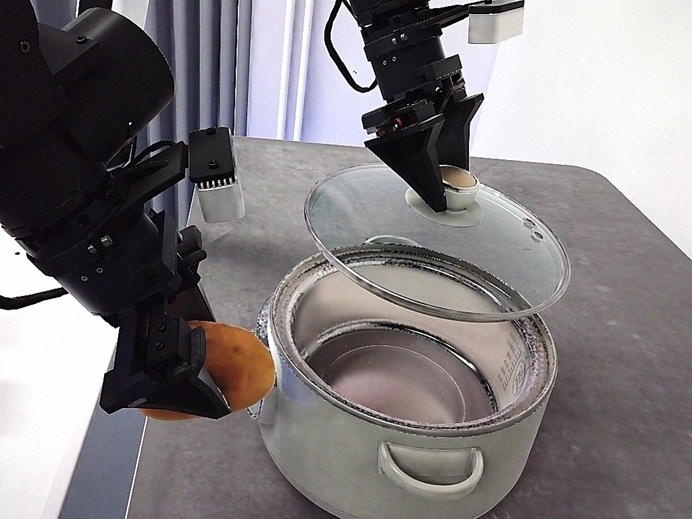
What's the 3D distance the spot at pixel column 199, row 412 to the clear glass lid seen at column 461, row 249?
About 23.3 cm
Which has the larger distance to the camera, the clear glass lid seen at column 461, row 249 or the spot at pixel column 609, row 388?
The spot at pixel column 609, row 388
which is nearer, the spot at pixel column 57, row 144 or the spot at pixel column 219, row 20
The spot at pixel column 57, row 144
Is the spot at pixel column 661, row 16 or the spot at pixel column 199, row 412 the nearer one?
The spot at pixel column 199, row 412
How far is the spot at pixel column 181, row 478 away from the spot at pixel column 609, row 388?
About 46.1 cm
Checking: how far is the spot at pixel column 181, row 478 from my camera right now?
About 49.9 cm
Camera distance of the spot at pixel column 530, row 444?
About 47.0 cm
